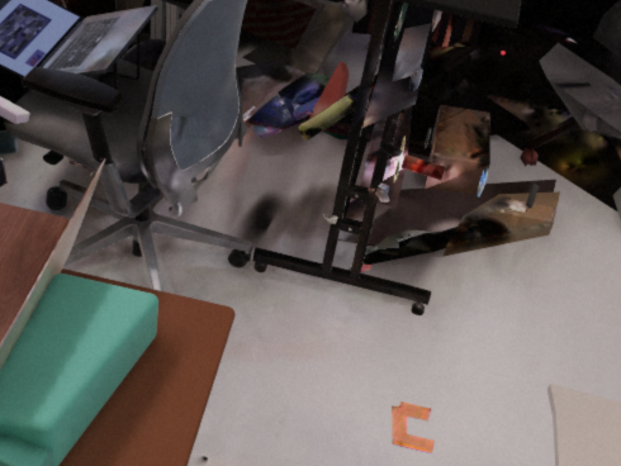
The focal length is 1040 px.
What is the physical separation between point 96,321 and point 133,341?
0.282 feet

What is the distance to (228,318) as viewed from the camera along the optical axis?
89.93 inches

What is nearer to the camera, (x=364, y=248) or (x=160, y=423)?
(x=160, y=423)

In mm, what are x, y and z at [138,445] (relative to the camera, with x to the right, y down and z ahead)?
(-331, 408, 2015)

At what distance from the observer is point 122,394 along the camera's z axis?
6.876 ft

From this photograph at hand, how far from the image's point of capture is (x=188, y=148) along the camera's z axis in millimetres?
2680

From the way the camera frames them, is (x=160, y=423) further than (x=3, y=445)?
Yes

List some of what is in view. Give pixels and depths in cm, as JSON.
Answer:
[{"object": "grey chair", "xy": [165, 162], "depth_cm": 264.0}, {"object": "silver laptop", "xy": [24, 38], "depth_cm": 284.8}, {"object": "teal container", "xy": [39, 402], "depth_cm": 186.2}]

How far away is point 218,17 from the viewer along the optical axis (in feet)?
8.014

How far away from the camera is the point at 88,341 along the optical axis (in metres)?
1.994

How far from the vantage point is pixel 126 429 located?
203.6cm

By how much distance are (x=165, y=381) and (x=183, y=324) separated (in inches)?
6.30

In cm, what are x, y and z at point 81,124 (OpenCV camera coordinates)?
(-61.8, -29.3, 280.7)

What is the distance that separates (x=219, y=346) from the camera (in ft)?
7.293

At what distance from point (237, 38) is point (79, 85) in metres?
0.444

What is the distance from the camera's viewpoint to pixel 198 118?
2662mm

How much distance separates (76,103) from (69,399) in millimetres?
860

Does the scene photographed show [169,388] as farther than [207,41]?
No
